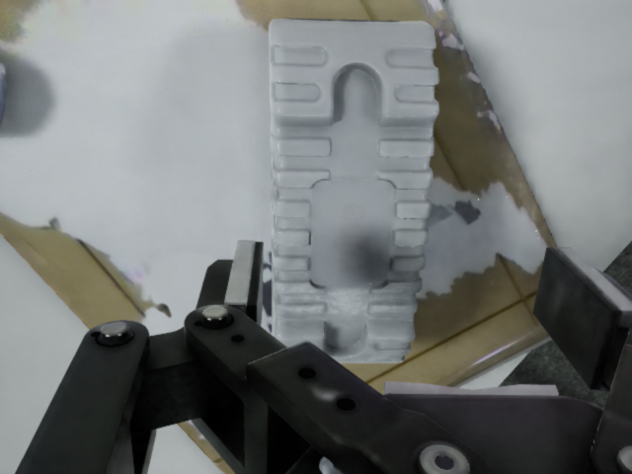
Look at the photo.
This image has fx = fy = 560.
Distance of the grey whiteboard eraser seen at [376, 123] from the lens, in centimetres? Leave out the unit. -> 18.9
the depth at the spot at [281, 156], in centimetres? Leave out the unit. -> 18.7
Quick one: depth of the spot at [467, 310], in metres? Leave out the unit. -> 0.274
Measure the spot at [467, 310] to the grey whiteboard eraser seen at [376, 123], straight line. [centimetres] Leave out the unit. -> 12.5
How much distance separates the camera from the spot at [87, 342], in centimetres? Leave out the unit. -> 10.5
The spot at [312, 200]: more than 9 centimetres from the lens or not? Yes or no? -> yes
